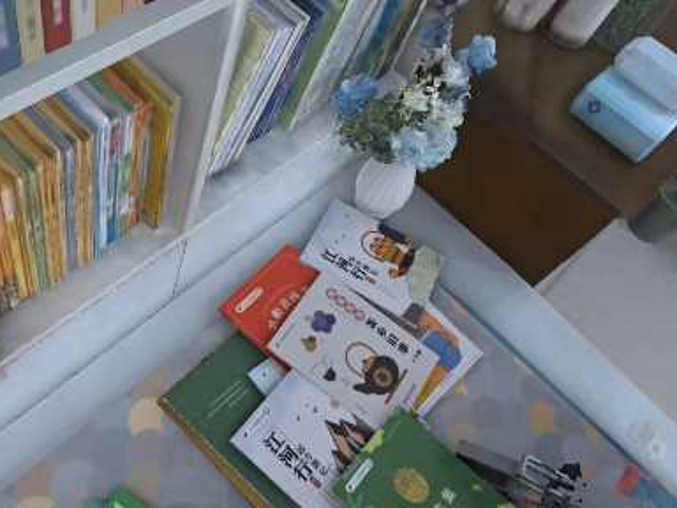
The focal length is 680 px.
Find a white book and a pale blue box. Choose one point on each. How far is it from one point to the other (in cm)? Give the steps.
White book: at (311, 343), depth ≈ 99.6 cm
Pale blue box: at (607, 96), depth ≈ 100.9 cm
Offset across the image ≈ 57.1 cm
Depth offset = 100.9 − 99.6 = 1.3 cm
Total distance = √(offset across the image² + depth offset²) = √(57.1² + 1.3²) = 57.1 cm
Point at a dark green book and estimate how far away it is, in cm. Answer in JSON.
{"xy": [228, 401], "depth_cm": 95.6}
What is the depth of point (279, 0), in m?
0.807
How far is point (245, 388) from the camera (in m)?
0.970
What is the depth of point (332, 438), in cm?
94.2
